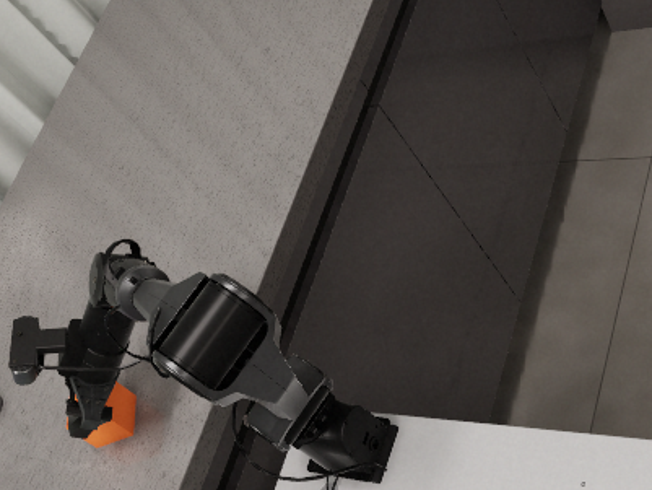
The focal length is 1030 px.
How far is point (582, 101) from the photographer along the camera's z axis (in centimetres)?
237.1

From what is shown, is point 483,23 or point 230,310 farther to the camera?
point 483,23

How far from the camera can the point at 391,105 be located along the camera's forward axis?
5.358 feet

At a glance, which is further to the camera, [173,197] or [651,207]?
[651,207]

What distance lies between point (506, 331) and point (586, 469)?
0.903 m

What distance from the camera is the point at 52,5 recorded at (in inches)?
73.63

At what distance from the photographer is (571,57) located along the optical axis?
2.226 metres

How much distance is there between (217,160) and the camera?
152.4 centimetres

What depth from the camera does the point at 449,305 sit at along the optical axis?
1791 mm

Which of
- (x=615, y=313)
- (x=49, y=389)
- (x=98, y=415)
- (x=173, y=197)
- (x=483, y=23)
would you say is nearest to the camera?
(x=98, y=415)

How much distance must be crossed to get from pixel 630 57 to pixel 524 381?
2.726 feet

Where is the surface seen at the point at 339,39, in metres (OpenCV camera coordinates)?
(0.019, -0.303, 1.535)

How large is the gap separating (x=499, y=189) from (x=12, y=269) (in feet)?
2.930

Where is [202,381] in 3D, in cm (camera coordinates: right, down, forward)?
(-10.5, 11.6, 87.9)

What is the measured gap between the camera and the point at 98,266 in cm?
108.6

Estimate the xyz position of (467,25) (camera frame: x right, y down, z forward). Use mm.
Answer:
(251, -389, 1840)

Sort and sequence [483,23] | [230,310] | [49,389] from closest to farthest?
[230,310], [49,389], [483,23]

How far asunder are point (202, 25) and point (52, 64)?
33.7 centimetres

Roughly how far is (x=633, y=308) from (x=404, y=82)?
2.303ft

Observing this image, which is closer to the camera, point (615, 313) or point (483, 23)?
point (483, 23)

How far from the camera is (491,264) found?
1923mm

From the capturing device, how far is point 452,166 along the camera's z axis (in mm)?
1798

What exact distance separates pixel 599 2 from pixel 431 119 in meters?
0.833
